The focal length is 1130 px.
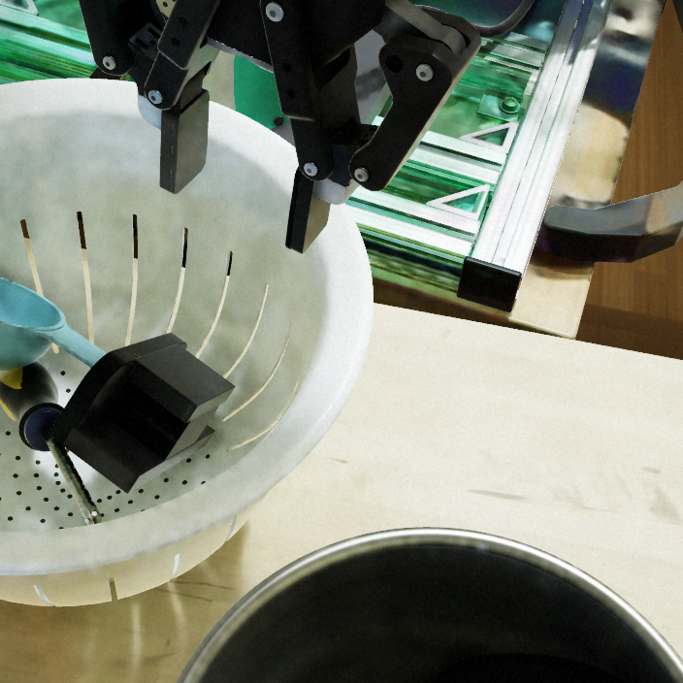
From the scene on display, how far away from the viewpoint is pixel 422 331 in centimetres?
68.0

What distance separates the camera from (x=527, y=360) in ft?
2.205

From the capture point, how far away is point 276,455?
0.436m

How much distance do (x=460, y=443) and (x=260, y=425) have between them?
0.386ft

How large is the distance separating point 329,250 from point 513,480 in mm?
191

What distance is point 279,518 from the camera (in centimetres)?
59.7

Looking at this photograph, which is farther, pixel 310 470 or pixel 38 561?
pixel 310 470

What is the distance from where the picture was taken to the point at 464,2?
3.279 feet

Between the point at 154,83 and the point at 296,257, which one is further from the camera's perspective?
the point at 296,257

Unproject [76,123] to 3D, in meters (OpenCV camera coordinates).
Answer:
(-0.130, -0.107, 0.558)

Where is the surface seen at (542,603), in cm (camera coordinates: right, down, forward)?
(8.5, 11.0, 47.8)

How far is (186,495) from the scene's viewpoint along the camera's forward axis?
1.403 ft

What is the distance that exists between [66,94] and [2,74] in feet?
1.233

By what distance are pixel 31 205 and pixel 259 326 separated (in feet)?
0.434

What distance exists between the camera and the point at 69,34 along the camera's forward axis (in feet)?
2.881

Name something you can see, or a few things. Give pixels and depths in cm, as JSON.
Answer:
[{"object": "turquoise scoop", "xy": [153, 406], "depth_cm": 53.0}, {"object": "screwdriver", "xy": [34, 407], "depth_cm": 52.8}]

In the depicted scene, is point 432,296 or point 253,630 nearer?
point 253,630

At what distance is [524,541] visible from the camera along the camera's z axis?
59.8cm
